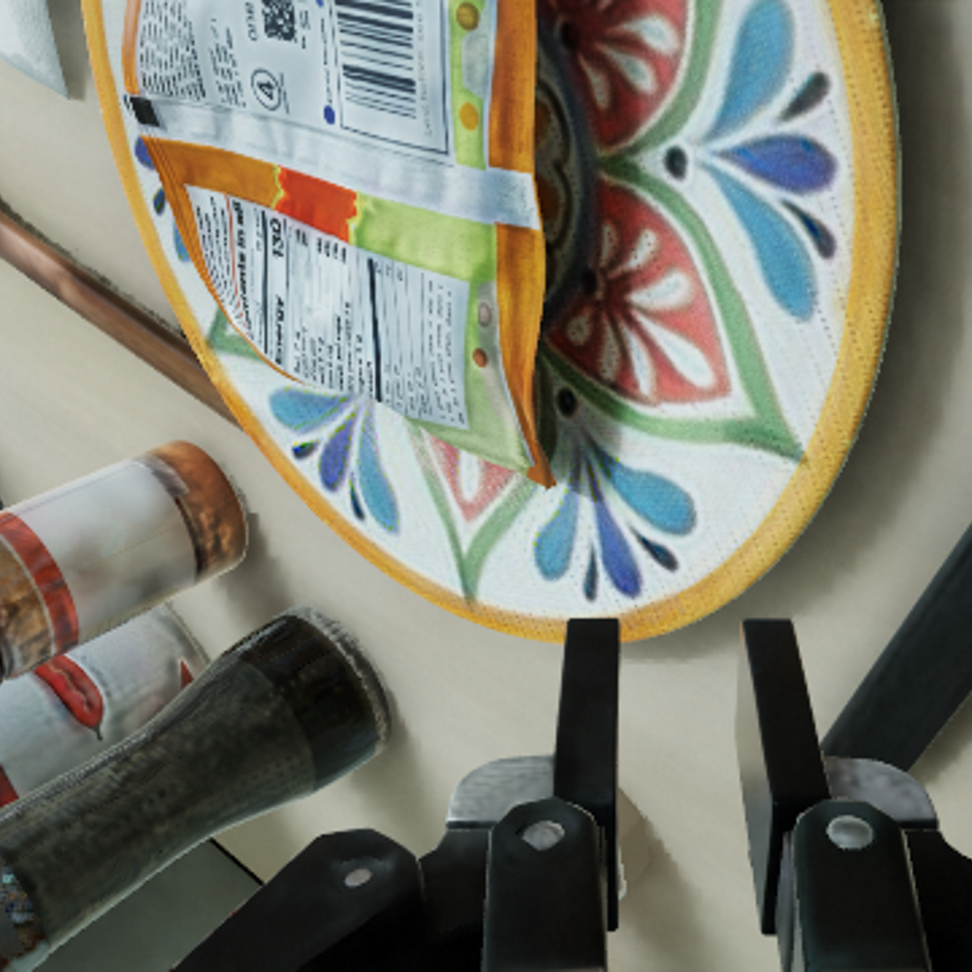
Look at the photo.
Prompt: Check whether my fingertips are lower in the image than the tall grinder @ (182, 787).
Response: no

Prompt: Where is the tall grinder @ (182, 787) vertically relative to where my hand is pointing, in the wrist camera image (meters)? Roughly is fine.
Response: 0.17 metres down

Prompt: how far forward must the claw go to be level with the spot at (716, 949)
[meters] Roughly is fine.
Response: 0.12 metres

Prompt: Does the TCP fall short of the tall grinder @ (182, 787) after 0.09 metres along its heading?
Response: yes

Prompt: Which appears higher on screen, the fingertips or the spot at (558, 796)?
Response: the fingertips

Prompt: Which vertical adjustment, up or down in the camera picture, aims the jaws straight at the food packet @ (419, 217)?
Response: up

